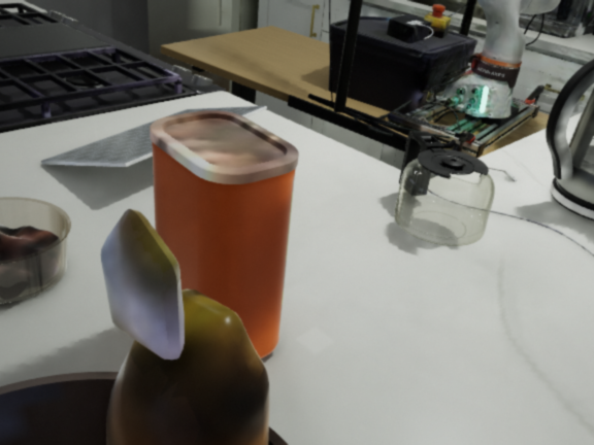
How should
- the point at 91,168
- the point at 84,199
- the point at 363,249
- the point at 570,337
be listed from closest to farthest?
the point at 570,337 → the point at 363,249 → the point at 84,199 → the point at 91,168

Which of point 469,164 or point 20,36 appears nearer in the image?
point 469,164

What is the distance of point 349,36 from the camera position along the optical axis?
62.91 inches

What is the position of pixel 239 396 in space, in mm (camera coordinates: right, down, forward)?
(-29, 89, 307)

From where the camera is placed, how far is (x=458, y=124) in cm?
163.4

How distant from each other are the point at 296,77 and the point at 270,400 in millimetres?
1550

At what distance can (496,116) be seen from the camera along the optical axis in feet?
5.503

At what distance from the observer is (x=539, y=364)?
23.21 inches

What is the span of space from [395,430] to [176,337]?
0.931 feet

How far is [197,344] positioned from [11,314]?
1.185ft

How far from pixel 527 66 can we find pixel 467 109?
610mm

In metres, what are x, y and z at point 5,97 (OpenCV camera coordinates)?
(-0.526, -0.226, 1.095)

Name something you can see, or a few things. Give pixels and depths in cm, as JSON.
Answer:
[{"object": "chequered board", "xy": [130, 151], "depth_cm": 82.3}, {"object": "coffee jar", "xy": [437, 210], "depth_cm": 74.2}]

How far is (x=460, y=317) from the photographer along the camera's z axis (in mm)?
644

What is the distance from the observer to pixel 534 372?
579 mm

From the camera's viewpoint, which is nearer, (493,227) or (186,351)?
(186,351)

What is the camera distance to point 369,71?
5.715 feet

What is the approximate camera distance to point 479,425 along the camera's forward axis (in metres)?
0.514
